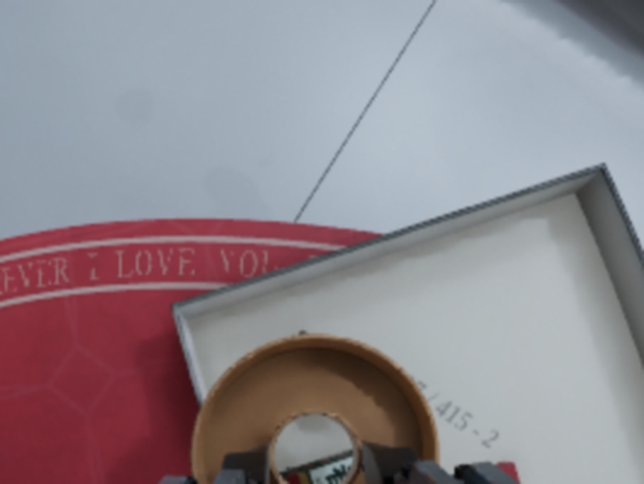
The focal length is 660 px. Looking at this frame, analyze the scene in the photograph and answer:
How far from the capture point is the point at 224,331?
0.300 m

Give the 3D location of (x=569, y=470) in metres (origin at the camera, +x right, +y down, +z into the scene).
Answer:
(0.119, 0.109, 0.288)

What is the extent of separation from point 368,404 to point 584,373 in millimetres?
130

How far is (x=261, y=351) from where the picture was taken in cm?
22.2

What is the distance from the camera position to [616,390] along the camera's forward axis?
0.982ft

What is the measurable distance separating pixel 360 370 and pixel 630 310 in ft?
0.506

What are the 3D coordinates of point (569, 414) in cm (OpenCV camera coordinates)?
(11.9, 8.3, 29.5)

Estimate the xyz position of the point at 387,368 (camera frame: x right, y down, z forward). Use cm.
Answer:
(2.3, 4.4, 22.9)

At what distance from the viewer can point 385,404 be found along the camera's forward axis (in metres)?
0.234

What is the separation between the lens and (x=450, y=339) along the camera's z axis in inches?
11.95

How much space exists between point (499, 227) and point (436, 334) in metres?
0.063

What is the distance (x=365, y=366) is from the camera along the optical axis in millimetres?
237

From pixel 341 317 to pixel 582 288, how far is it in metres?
0.122

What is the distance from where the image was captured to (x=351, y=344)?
8.83 inches

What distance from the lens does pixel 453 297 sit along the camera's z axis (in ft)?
1.014

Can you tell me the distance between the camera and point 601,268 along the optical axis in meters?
0.316
